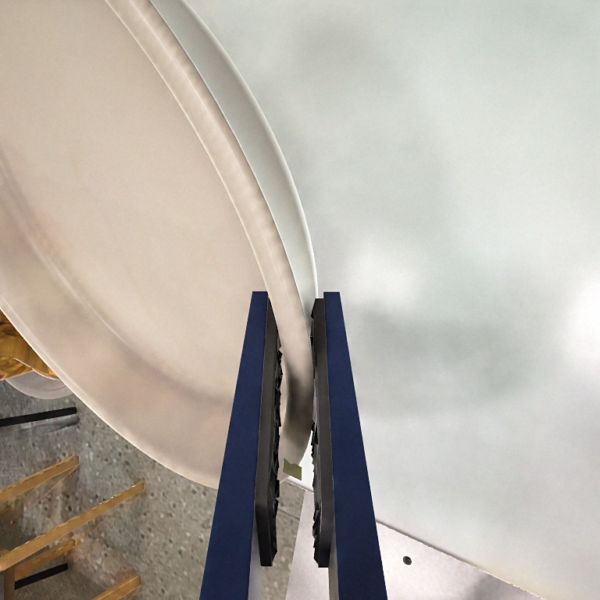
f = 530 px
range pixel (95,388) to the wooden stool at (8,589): 1289 mm
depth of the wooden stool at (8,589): 1201 mm
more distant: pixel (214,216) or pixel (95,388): Pixel (95,388)
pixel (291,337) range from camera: 103 mm
